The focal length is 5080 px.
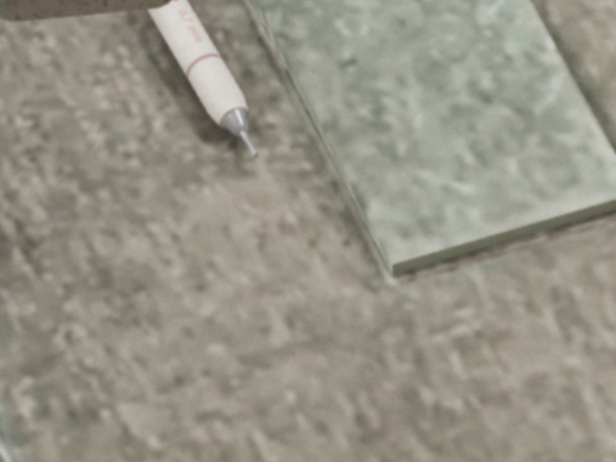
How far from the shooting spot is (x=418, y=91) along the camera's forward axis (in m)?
1.262

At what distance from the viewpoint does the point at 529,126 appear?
125.5cm

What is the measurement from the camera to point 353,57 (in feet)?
4.163

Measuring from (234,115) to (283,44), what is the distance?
0.029 metres

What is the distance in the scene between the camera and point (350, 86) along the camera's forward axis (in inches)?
49.72

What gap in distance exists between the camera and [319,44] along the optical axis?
127.1cm

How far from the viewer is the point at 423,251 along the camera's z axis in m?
1.229

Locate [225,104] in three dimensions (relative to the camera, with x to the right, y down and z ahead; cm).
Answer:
(-2.0, -3.1, 125.2)

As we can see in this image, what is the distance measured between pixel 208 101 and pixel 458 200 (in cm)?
6.8

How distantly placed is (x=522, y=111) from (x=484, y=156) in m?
0.018

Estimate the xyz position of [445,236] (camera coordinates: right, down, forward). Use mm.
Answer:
(33, 1, 1232)

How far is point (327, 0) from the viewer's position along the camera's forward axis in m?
1.281

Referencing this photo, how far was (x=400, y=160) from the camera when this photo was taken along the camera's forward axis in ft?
4.093

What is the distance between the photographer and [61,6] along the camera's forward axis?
42.88 inches

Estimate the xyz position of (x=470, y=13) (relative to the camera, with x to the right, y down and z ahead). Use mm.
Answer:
(41, -55, 1279)
